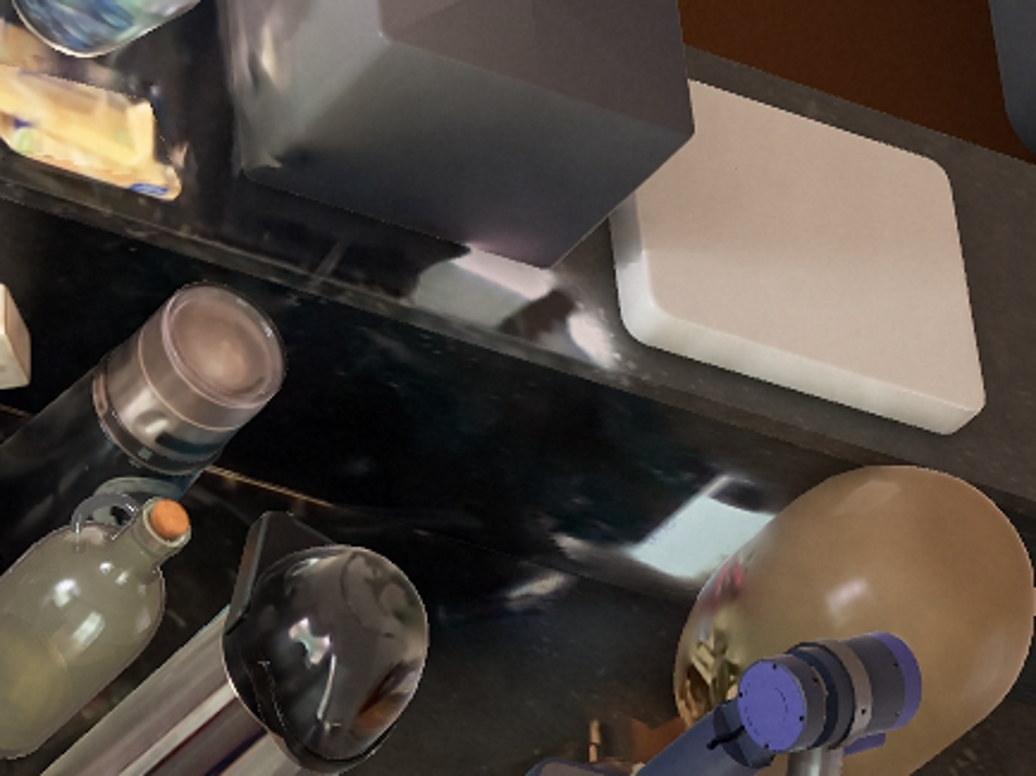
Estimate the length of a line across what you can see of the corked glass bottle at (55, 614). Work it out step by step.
Actual size ~ 9.6 cm
Opposite edges: (9, 568), (116, 675)
Size in pixels = sqrt((116 - 9)**2 + (675 - 568)**2) = 151 px
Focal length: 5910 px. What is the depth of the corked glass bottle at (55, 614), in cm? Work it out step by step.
Depth = focal length * actual size / size in pixels = 5910 * 9.6 / 151 = 375.7 cm
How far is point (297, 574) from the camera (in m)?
3.586
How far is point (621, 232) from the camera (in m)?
4.037
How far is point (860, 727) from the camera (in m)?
3.500
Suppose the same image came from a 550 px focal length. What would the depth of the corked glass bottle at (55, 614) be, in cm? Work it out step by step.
Depth = focal length * actual size / size in pixels = 550 * 9.6 / 151 = 35.0 cm
